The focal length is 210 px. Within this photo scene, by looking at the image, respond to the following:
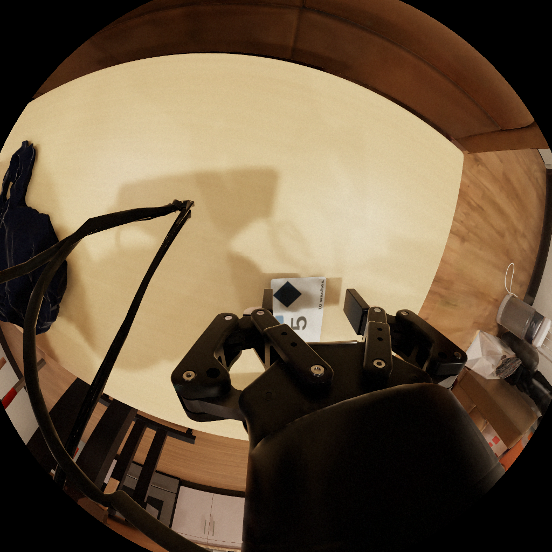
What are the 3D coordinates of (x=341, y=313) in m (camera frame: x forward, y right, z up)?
(0.194, 0.064, -0.036)

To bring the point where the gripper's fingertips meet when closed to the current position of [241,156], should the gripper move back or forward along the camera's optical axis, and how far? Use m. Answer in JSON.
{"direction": "back", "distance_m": 0.025}

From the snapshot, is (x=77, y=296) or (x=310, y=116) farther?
(x=77, y=296)

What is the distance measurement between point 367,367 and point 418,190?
178 mm

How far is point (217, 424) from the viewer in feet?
0.83

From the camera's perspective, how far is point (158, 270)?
175mm

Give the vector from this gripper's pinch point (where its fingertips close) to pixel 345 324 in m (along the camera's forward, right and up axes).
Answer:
(0.027, 0.042, -0.031)

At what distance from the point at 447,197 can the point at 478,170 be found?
0.89 metres

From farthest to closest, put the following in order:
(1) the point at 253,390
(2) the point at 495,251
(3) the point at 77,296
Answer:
(2) the point at 495,251 → (3) the point at 77,296 → (1) the point at 253,390

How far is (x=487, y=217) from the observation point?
586mm

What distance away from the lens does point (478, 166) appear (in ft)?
1.68

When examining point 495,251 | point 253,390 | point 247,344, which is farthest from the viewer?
point 495,251

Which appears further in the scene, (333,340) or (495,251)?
(495,251)

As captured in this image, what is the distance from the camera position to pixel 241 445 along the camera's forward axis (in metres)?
1.00

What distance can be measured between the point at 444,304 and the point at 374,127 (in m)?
0.92

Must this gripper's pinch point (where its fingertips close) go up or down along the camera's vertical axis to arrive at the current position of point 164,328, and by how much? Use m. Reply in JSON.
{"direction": "down", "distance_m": 0.038}

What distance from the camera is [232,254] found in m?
0.17

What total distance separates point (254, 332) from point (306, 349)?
0.04m

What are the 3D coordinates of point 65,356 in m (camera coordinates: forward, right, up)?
(0.217, -0.381, -0.145)

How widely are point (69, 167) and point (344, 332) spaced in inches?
14.41

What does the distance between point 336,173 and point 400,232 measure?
82mm

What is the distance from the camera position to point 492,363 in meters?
0.64

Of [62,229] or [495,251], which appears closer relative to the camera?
[62,229]

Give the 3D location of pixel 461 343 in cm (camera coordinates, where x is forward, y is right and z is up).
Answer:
(80.7, 105.6, -38.2)

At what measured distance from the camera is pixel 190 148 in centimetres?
14.2

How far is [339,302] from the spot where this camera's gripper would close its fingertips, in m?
0.04

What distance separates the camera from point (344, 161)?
14.9cm
